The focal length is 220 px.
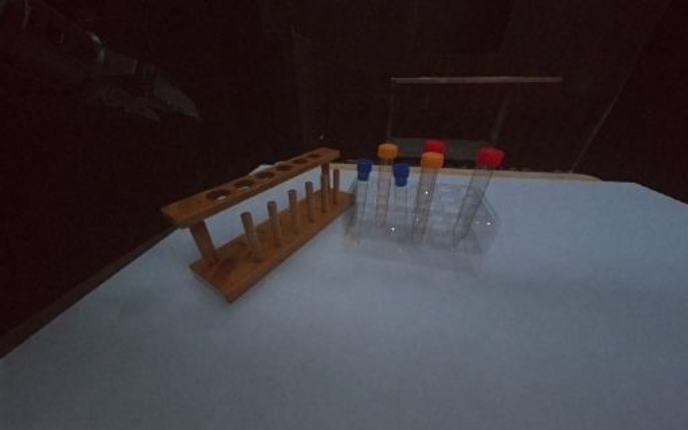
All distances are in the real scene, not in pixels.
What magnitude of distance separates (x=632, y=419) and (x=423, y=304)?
135 millimetres

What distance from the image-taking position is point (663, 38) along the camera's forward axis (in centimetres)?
85.1

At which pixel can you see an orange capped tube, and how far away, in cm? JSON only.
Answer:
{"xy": [425, 183], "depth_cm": 23.0}

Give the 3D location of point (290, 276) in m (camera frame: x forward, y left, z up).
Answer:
(0.240, 0.059, -0.068)

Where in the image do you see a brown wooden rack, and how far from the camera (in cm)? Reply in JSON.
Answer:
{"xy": [230, 281], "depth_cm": 21.2}

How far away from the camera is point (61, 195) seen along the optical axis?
715 mm

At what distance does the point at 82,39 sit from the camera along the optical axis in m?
0.216

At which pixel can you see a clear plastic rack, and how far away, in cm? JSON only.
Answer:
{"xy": [483, 237], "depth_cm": 22.6}

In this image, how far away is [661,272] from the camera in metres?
0.240

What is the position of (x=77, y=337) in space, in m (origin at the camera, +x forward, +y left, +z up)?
(0.182, 0.223, -0.103)

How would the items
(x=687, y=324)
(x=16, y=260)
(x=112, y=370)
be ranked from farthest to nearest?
(x=16, y=260) → (x=687, y=324) → (x=112, y=370)

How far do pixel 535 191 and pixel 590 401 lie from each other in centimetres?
36.8

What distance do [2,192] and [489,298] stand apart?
1179 mm

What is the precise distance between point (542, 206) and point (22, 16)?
64.2cm

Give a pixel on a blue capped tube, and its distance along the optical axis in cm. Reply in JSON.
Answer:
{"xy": [360, 184], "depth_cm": 22.7}

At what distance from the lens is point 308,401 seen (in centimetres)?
14.8

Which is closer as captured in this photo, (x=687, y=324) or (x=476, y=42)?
(x=687, y=324)

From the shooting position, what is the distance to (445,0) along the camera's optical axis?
1.240m

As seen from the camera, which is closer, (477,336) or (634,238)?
(477,336)

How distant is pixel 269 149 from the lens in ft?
4.686

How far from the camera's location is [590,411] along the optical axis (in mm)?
142

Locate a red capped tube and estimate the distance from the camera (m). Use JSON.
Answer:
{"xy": [475, 184], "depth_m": 0.219}
